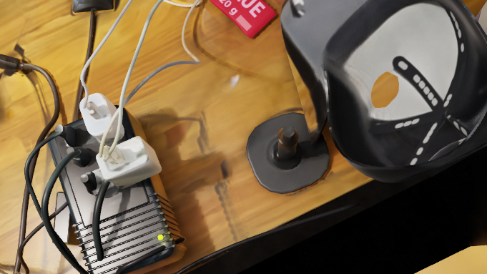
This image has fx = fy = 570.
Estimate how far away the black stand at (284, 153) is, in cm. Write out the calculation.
Actual size ≈ 8.8 cm
Endpoints: (251, 167), (324, 138)
Size in the image = √((324 − 251)² + (167 − 138)²) = 79 px
Distance = focal length × actual size / size in the image = 570 × 8.8 / 79 = 63.5 cm
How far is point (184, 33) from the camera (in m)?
0.656
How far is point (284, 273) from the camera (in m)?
0.881
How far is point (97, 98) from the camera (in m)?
0.567
